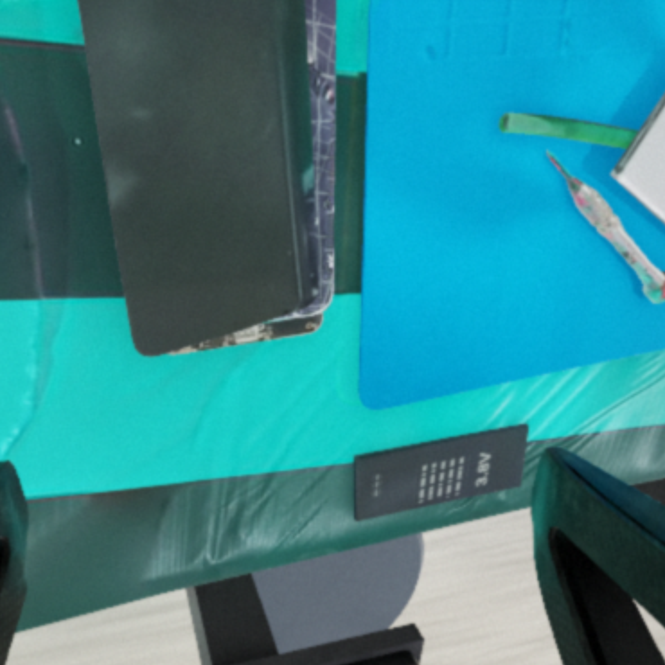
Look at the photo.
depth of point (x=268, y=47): 195 mm
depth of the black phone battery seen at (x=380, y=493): 326 mm
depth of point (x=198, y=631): 411 mm
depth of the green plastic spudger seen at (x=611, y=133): 279 mm
